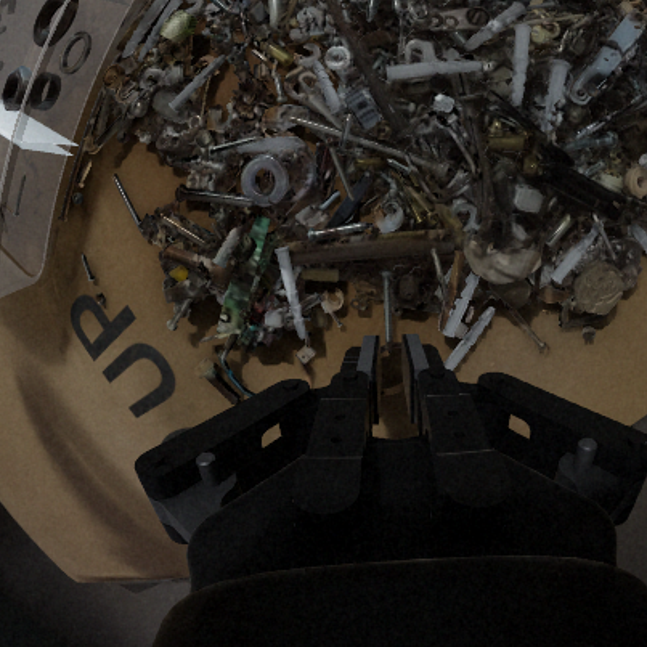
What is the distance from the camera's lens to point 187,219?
17.0cm

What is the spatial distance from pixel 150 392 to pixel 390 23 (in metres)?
0.236

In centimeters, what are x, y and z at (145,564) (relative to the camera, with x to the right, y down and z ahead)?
(-18.9, 23.7, 29.0)

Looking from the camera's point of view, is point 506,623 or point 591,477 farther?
point 591,477

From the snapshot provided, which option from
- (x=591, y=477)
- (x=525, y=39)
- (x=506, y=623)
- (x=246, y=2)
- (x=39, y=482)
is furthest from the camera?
(x=39, y=482)

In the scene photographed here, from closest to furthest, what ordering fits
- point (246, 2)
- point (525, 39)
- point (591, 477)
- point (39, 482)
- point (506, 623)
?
point (506, 623) < point (591, 477) < point (525, 39) < point (246, 2) < point (39, 482)

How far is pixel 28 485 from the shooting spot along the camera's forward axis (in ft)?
0.976

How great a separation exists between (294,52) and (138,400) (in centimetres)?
21.2

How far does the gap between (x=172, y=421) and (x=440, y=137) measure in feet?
0.706

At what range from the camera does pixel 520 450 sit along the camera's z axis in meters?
0.097

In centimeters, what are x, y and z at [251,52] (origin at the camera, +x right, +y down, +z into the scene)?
(-4.0, -12.3, 13.8)

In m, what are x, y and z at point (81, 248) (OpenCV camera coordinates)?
(-0.145, -0.040, 0.184)

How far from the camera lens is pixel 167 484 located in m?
0.077

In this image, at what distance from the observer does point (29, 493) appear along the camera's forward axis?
0.995 ft

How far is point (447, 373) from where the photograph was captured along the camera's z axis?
11.2 cm

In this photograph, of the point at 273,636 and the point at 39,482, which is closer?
the point at 273,636

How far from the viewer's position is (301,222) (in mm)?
158

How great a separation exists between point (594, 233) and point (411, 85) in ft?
0.342

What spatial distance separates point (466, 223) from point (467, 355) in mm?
67

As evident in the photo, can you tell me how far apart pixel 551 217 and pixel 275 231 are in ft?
0.408

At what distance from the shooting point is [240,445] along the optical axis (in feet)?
0.305

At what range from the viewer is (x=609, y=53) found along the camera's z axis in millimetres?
95

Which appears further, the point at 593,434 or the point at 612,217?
the point at 612,217
